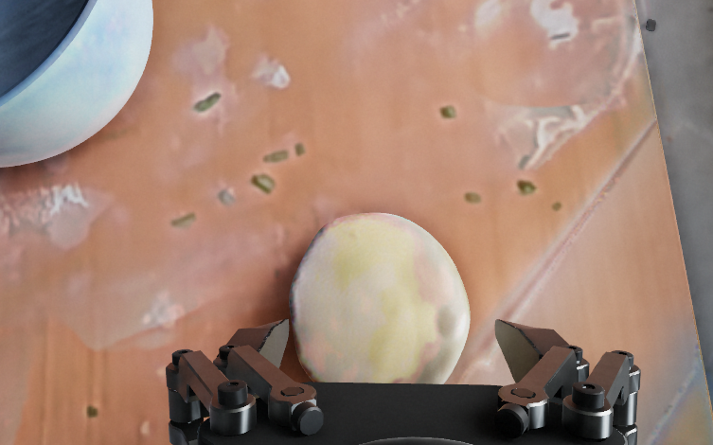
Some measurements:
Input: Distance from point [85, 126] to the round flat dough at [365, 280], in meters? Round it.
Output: 0.15
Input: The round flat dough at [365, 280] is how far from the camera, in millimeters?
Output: 236
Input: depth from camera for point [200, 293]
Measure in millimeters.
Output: 263
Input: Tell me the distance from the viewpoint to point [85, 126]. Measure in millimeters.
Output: 244
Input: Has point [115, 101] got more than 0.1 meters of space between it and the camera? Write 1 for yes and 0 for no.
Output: 1
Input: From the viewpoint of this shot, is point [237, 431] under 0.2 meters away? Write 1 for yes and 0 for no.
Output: 1
